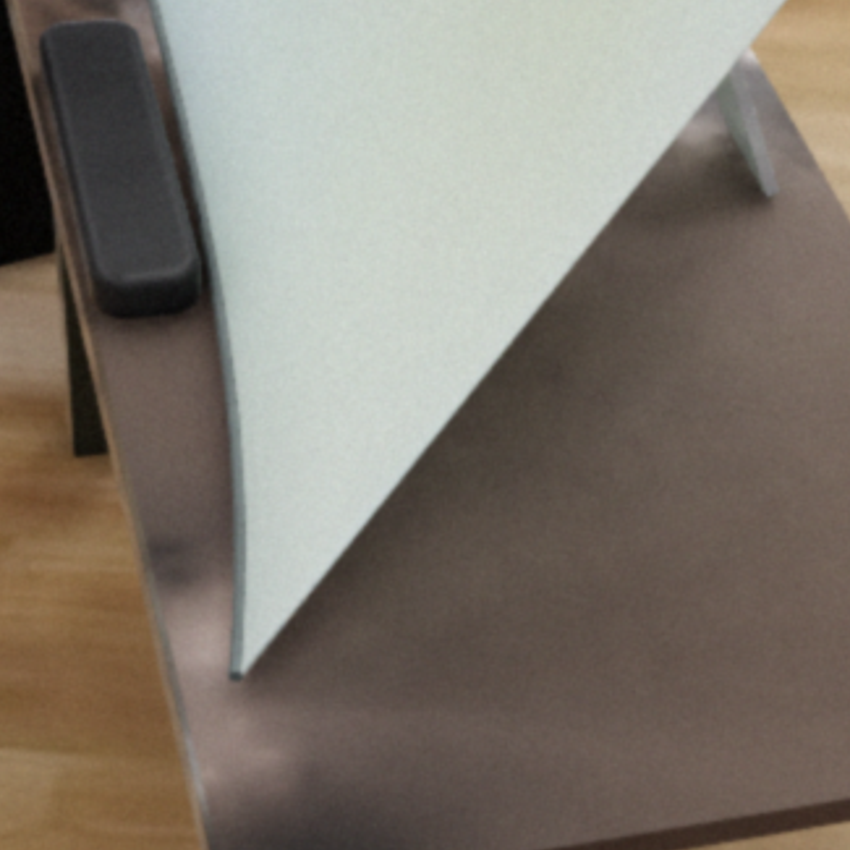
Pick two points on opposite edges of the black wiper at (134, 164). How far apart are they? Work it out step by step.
Actual span ≈ 2.9 cm
Edges: (65, 180), (172, 156)
Span in pixels = sqrt((172 - 65)^2 + (180 - 156)^2) = 110 px
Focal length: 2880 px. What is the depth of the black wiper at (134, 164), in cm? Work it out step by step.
Depth = focal length * actual span / span in pixels = 2880 * 2.9 / 110 = 75.9 cm
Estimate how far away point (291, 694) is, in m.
0.650
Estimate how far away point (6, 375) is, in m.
1.036
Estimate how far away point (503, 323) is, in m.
0.621
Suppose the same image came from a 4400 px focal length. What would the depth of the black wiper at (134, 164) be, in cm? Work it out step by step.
Depth = focal length * actual span / span in pixels = 4400 * 2.9 / 110 = 116.0 cm
